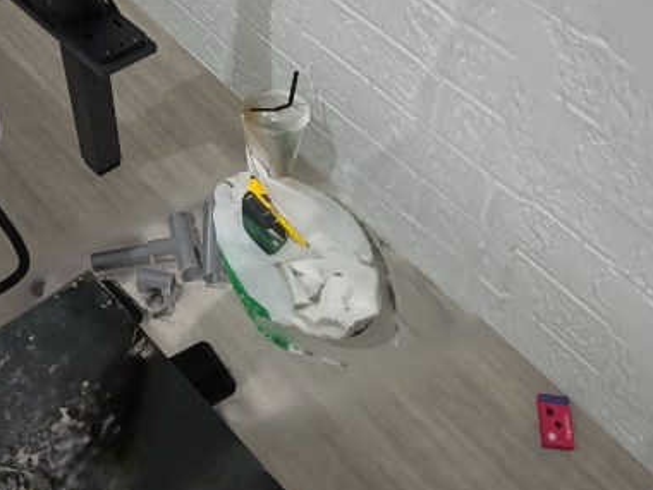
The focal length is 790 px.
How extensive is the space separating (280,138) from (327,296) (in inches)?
9.00

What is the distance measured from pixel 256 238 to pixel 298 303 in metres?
0.11

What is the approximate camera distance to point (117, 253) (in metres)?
1.05

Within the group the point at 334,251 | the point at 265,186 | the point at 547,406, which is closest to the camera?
the point at 547,406

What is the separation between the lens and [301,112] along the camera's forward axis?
1.08m

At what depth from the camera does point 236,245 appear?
105.0cm

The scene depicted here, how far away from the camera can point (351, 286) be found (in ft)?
3.36

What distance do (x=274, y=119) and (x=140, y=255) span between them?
258 mm

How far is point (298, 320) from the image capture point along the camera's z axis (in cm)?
99.1

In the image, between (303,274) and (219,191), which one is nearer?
(303,274)

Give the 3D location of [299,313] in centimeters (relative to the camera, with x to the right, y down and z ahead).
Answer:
(-3.4, 8.7, 99.8)

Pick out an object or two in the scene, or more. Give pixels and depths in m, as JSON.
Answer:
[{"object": "white plastic bag", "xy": [342, 277], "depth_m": 1.035}, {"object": "short grey cylinder", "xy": [153, 281], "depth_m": 1.024}, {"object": "clear drink cup", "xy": [270, 159], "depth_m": 1.107}]

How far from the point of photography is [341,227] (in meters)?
1.09

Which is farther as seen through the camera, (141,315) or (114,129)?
(114,129)

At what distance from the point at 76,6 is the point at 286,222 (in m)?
0.39

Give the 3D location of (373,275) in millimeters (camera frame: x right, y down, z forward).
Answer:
(62, 41, 1045)

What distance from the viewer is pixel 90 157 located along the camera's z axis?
3.729 ft

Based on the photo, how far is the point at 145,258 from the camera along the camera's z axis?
1.06 meters
